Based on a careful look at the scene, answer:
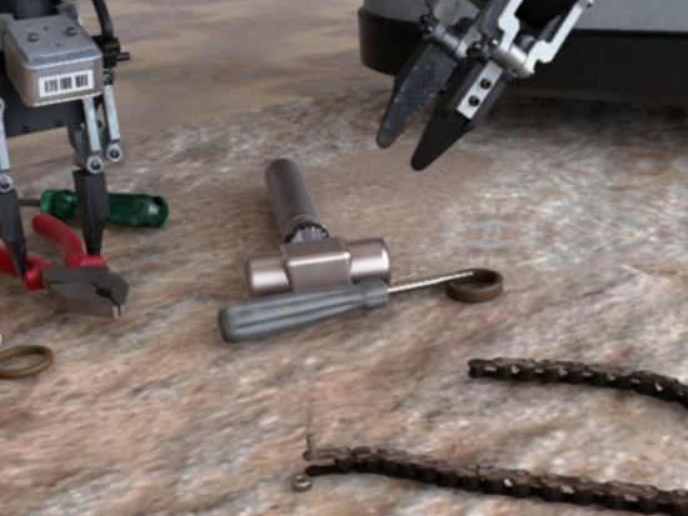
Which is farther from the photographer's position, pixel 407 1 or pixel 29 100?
pixel 407 1

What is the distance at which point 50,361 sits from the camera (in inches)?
25.56

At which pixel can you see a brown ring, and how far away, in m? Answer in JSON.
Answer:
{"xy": [16, 350], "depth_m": 0.664}

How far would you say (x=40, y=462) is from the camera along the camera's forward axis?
1.820 feet

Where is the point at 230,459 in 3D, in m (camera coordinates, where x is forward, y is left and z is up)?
(0.543, 0.049, -0.087)

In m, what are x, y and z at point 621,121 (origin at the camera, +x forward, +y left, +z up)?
(1.042, -0.229, 0.113)

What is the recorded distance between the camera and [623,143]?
977 millimetres

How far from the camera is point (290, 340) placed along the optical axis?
0.659 metres

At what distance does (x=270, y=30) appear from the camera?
1866 mm

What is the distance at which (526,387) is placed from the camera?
0.584 m

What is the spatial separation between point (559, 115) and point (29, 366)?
580 millimetres

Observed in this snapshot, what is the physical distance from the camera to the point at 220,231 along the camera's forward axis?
0.826 metres

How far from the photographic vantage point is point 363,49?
3.483 feet

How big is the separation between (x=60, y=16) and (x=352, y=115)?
0.487 meters

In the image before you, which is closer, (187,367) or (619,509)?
(619,509)

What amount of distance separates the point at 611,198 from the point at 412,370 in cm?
29.0

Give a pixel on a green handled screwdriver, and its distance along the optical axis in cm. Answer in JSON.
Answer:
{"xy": [125, 211], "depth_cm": 83.1}

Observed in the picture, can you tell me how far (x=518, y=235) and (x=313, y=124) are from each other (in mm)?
364

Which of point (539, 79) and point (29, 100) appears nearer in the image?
point (29, 100)

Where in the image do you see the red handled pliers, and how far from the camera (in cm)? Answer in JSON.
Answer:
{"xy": [95, 294], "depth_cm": 67.7}
